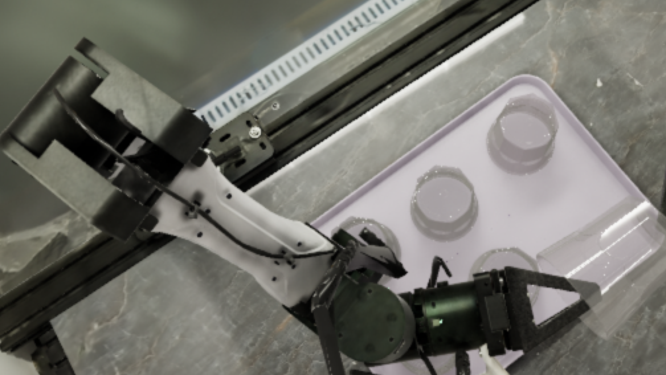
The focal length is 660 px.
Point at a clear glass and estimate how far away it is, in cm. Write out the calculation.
Position in the image: (621, 241)
Opposite edges: (582, 227), (649, 294)
Size in the image = sqrt((649 - 582)^2 + (294 - 227)^2) = 95 px
Real size: about 7.0 cm
Depth = focal length * real size / size in the image = 660 * 7.0 / 95 = 48.6 cm
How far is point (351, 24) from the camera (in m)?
0.889
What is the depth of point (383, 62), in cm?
88.1
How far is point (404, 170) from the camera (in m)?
0.831
